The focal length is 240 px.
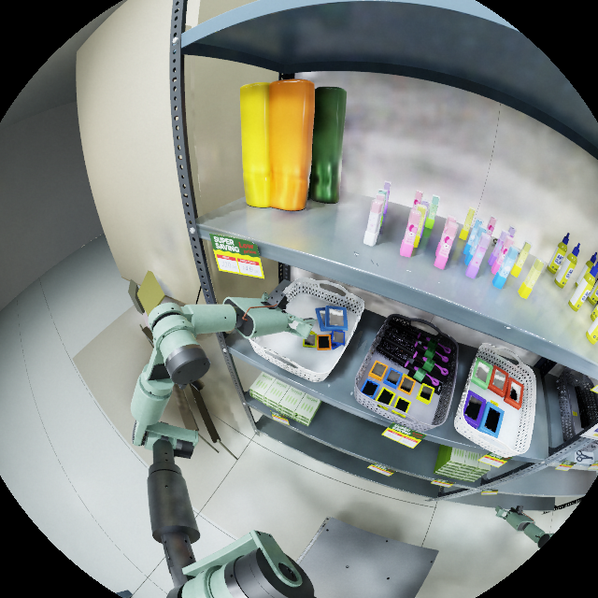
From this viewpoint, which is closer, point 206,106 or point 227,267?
point 227,267

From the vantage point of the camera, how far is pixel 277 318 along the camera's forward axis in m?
0.45

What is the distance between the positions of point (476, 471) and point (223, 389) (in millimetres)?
1506

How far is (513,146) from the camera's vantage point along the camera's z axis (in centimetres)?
32.8

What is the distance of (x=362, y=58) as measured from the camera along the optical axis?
345 mm

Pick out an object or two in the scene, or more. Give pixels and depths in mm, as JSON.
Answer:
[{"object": "orange cylinder", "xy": [296, 103], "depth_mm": 328}, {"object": "white basket", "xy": [510, 428], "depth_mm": 432}, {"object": "grey basket", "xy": [425, 420], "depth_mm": 508}, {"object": "dark green cylinder", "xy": [331, 136], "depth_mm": 422}]

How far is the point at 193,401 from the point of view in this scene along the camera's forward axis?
4.568 feet

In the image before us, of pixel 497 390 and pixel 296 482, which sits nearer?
pixel 497 390

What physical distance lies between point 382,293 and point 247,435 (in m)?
1.31

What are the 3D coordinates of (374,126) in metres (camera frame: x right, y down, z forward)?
(0.197, -0.453, 0.493)

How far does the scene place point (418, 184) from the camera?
0.53 m

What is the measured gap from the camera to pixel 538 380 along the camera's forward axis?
20.95 inches

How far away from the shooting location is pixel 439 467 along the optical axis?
25.36 inches

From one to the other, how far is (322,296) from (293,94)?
64.5cm

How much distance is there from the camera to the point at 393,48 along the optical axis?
0.25m

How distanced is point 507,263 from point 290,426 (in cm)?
89.7

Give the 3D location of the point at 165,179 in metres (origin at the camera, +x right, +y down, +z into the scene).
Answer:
(-0.895, -0.801, 1.298)
